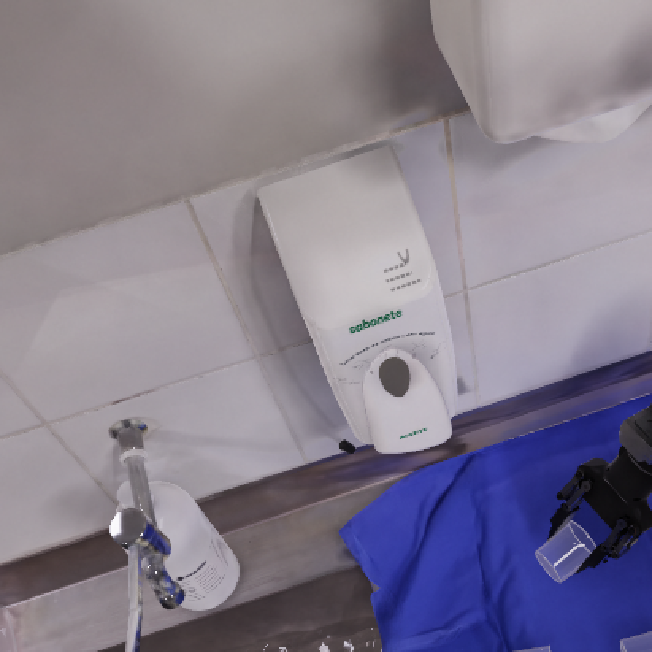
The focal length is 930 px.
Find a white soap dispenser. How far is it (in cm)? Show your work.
Pixel: (333, 253)
Opposite edges: (309, 330), (439, 285)
Size in pixels = √((439 - 309)² + (330 - 285)²) = 138 px
True size ≈ 10.2 cm
Depth = focal length × true size / size in pixels = 930 × 10.2 / 138 = 68.7 cm
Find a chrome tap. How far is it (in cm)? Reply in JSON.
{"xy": [145, 543], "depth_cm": 80.3}
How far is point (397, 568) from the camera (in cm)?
108.2
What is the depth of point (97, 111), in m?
0.620
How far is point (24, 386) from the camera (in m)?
0.813
